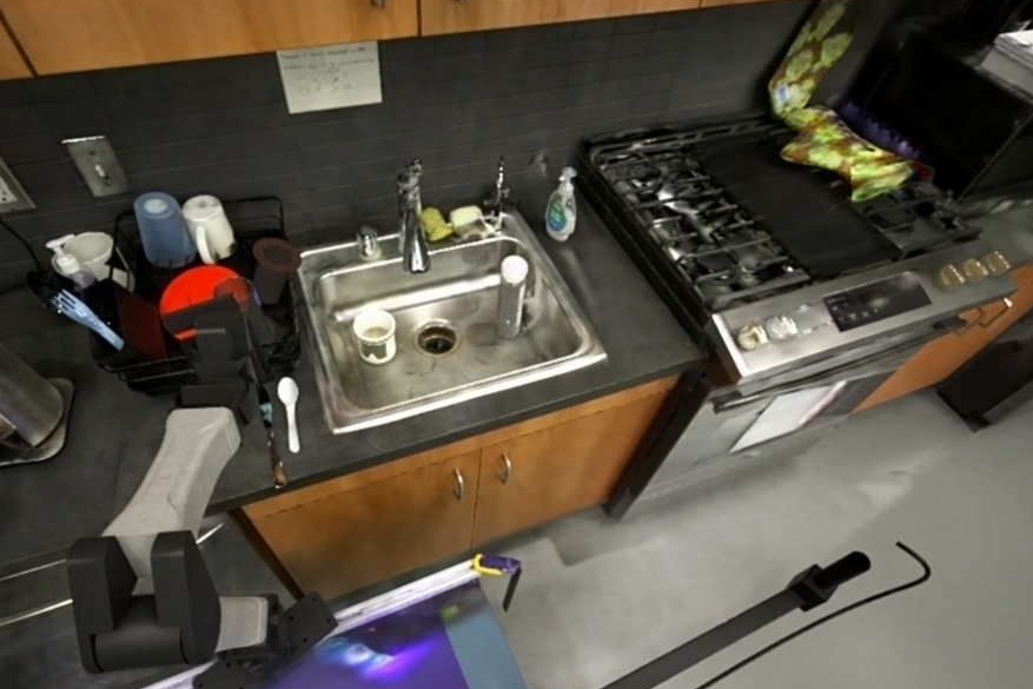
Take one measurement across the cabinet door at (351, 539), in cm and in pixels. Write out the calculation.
Real size ≈ 45.1 cm
Endpoints: (280, 562), (474, 502)
Size in the image = √((474 - 280)² + (562 - 502)²) = 203 px
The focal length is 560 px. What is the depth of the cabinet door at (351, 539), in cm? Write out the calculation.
Distance from the camera = focal length × real size / size in the image = 560 × 45.1 / 203 = 124.4 cm
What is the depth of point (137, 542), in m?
0.476
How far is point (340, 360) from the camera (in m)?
1.210
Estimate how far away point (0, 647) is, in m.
0.997
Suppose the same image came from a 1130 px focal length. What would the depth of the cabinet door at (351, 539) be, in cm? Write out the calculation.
Distance from the camera = focal length × real size / size in the image = 1130 × 45.1 / 203 = 251.0 cm
